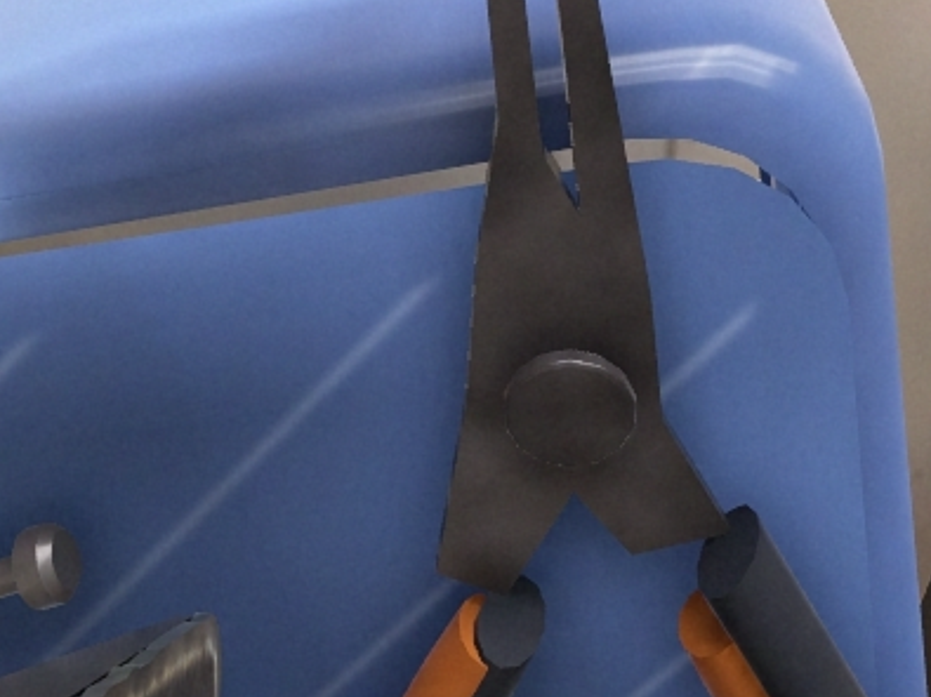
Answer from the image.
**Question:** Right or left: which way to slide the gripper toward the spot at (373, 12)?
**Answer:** left

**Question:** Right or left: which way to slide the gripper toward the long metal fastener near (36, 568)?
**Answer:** left

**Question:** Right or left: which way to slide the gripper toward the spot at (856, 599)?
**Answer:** right

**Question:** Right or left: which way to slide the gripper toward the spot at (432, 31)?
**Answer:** left

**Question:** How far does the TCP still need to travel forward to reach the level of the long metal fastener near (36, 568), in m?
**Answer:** 0.032

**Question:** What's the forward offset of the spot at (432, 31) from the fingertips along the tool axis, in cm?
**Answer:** 3.7

